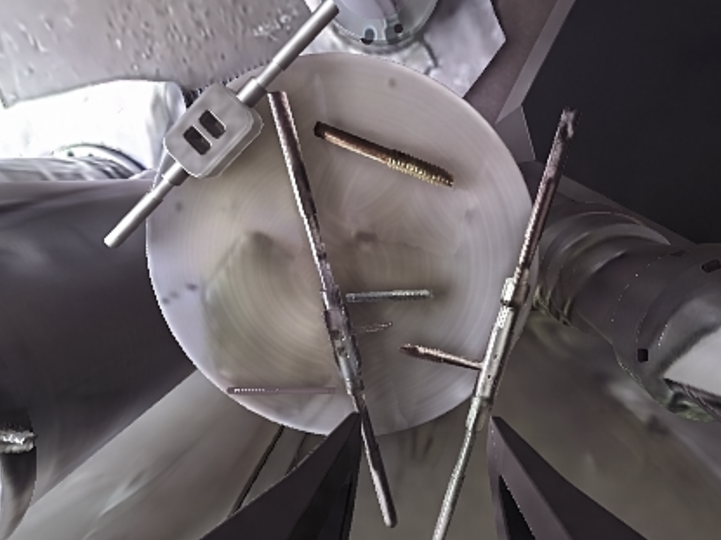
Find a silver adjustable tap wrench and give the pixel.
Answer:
[214, 99]

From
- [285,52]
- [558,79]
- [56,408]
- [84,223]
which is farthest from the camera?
[558,79]

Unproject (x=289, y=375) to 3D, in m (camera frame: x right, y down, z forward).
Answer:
(-0.040, 0.067, 0.232)

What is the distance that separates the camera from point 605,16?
43.1 centimetres

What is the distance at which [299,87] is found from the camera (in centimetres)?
18.3

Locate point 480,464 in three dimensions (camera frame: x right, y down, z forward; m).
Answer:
(0.148, 0.228, 0.391)

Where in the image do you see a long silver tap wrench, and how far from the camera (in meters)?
[518, 301], 0.174 meters

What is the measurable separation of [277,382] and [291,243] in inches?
3.66

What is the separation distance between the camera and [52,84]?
89.2cm

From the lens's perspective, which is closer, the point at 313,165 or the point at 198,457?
the point at 313,165

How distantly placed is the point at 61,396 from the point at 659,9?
2.638 feet

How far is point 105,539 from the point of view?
394 millimetres

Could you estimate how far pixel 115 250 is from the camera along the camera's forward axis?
1.148ft

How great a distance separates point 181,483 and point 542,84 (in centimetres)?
71.9

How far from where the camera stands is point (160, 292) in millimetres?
232

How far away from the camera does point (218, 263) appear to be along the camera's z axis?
8.64 inches

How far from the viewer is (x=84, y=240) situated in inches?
13.14

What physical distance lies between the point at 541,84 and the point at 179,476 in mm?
720

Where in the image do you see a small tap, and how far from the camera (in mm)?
(365, 146), 175 mm

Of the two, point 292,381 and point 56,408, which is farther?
point 56,408
